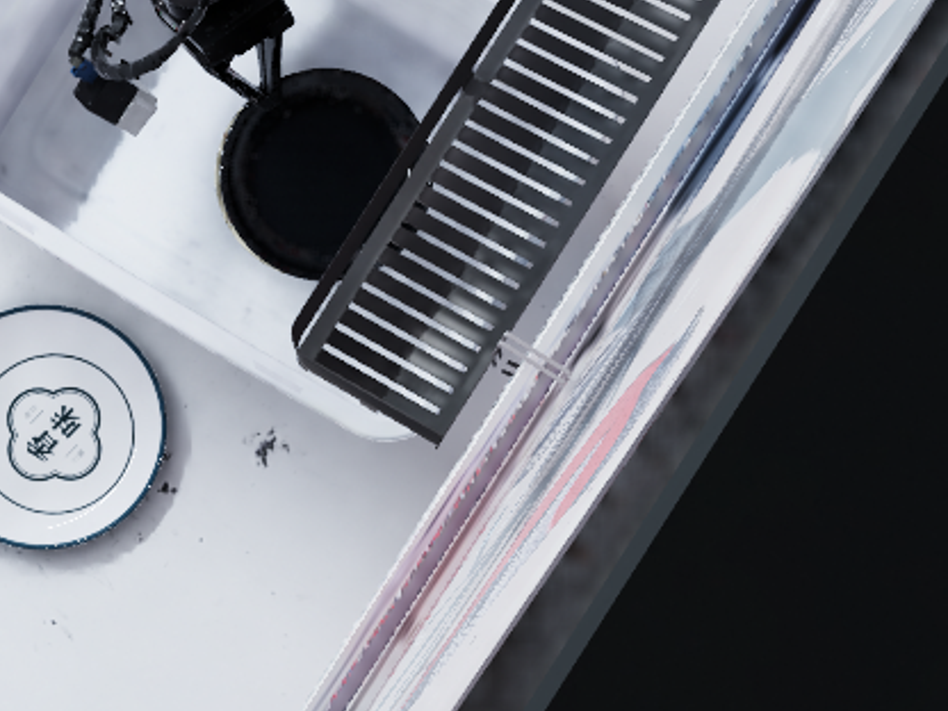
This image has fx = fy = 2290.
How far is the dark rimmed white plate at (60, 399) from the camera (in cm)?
166.6
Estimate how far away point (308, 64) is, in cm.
168.9
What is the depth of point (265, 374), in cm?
153.9
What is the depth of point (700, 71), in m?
1.70
